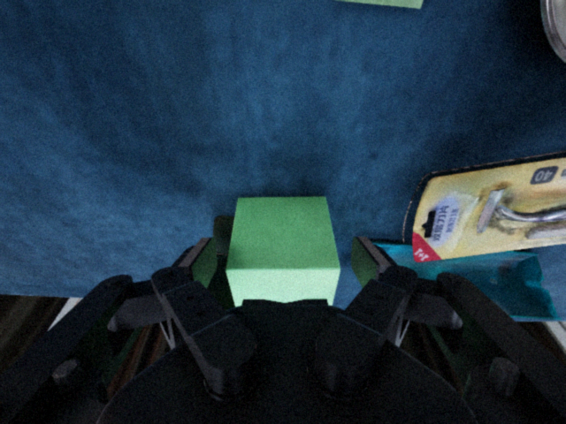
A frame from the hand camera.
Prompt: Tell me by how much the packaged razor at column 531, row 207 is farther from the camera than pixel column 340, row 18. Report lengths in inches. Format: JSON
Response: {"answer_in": 2.7}

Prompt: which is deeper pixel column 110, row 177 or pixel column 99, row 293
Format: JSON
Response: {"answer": "pixel column 110, row 177"}

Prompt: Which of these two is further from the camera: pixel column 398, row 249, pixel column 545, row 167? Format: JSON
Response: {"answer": "pixel column 398, row 249"}

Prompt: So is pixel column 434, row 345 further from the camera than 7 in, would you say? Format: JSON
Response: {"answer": true}

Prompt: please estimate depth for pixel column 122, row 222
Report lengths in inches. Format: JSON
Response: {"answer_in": 8.4}

